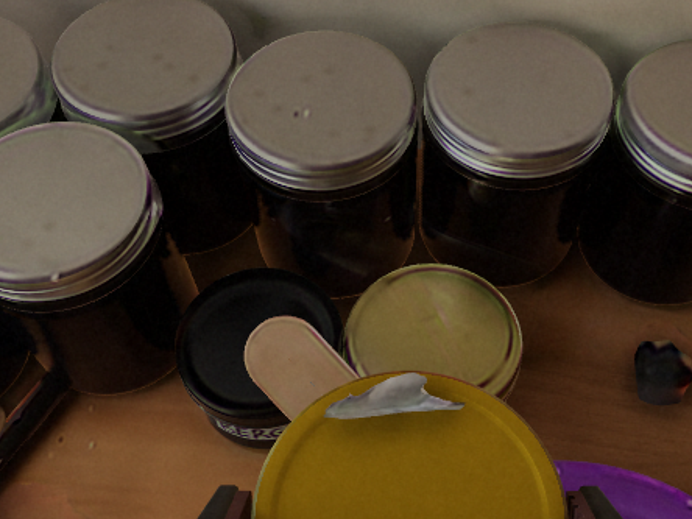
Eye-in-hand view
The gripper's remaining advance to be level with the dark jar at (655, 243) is 16.8 cm.
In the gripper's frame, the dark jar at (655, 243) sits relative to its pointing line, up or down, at 3.9 cm up.
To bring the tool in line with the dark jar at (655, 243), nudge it right.
